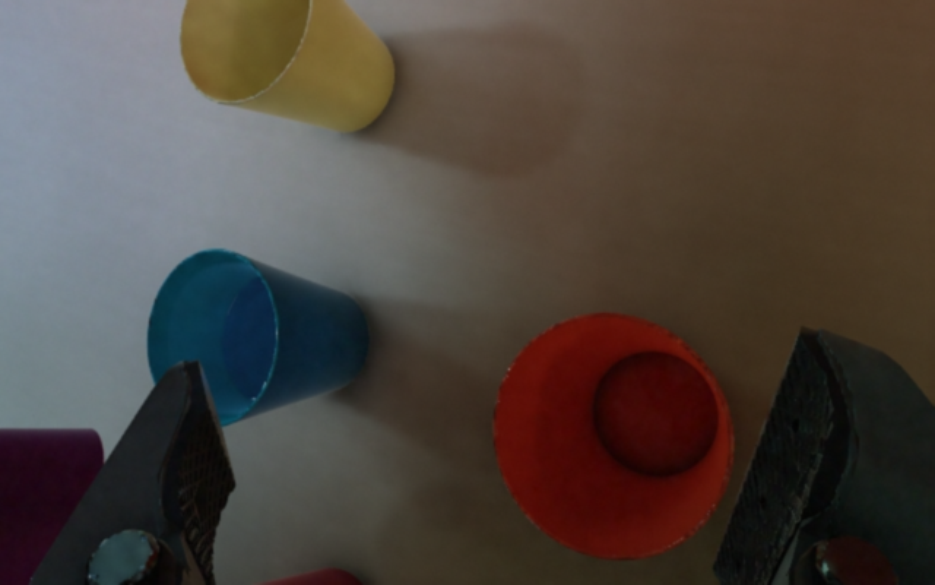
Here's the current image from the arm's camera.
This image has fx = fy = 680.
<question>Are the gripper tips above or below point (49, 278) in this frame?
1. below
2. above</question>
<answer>1</answer>
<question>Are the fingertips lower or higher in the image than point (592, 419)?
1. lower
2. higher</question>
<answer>2</answer>
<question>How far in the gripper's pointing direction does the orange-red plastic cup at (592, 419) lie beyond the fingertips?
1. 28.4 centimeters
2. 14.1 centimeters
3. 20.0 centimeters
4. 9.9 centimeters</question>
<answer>4</answer>
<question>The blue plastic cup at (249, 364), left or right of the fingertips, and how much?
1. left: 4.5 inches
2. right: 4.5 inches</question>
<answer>1</answer>
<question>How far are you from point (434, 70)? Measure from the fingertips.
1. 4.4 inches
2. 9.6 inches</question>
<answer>2</answer>
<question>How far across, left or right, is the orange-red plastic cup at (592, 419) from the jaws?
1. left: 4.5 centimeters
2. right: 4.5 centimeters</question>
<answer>2</answer>
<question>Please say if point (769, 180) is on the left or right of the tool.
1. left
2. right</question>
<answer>2</answer>
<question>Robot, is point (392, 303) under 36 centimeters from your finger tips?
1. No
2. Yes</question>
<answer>2</answer>
